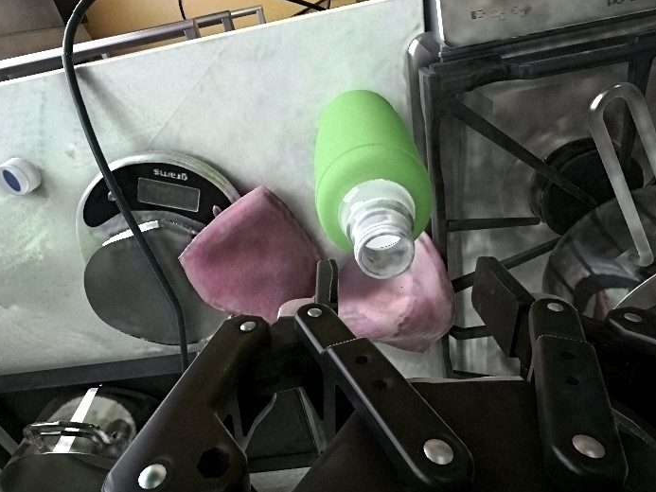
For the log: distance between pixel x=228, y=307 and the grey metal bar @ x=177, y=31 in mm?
around 258 mm
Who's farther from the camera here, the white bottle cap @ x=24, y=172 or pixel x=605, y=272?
the white bottle cap @ x=24, y=172
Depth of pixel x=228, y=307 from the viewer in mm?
around 366 mm
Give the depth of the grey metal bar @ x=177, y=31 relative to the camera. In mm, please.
around 389 mm
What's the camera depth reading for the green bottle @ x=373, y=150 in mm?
around 214 mm
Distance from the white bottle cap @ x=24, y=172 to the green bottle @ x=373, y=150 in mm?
around 325 mm
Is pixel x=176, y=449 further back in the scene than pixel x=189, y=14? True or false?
false
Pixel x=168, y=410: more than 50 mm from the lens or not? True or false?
true
